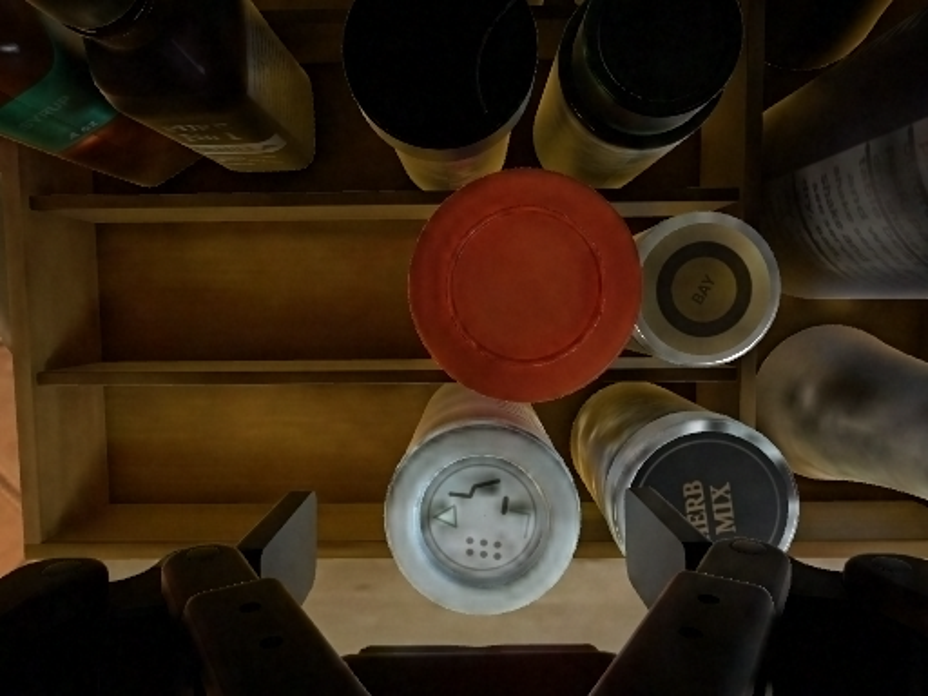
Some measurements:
The forward distance from the fingertips along the gripper's axis to the dark bottle located at (249, 78) is 4.1 cm.
From the wrist cam's viewpoint, getting the tool on the dark bottle located at (249, 78) means going up.
Seen from the wrist camera, the dark bottle located at (249, 78) is offset from the fingertips by 6.4 cm to the left.
